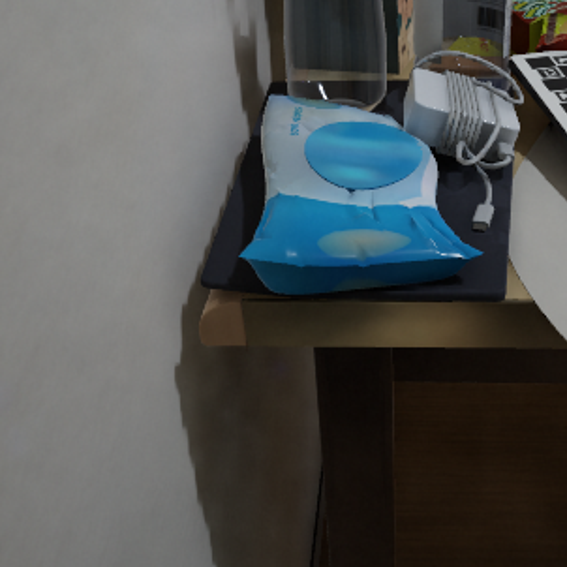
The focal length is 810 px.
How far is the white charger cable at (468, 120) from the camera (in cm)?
59.7
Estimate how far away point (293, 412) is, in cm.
95.3
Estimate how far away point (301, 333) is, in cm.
45.9
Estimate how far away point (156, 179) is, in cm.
42.9
